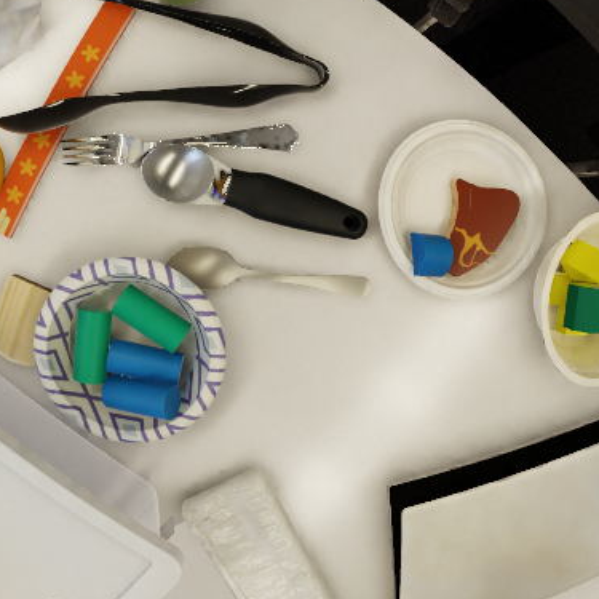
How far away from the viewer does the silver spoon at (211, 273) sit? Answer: Roughly 42.6 centimeters.
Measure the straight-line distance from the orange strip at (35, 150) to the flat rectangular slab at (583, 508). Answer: Best guess: 63.0 centimeters.
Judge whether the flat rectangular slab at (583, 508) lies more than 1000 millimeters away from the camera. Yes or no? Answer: no
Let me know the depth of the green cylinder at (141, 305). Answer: About 39.1 centimeters.
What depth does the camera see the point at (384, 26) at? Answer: The point at (384, 26) sits about 41.3 centimeters away.
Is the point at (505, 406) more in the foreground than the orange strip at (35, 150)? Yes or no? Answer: no
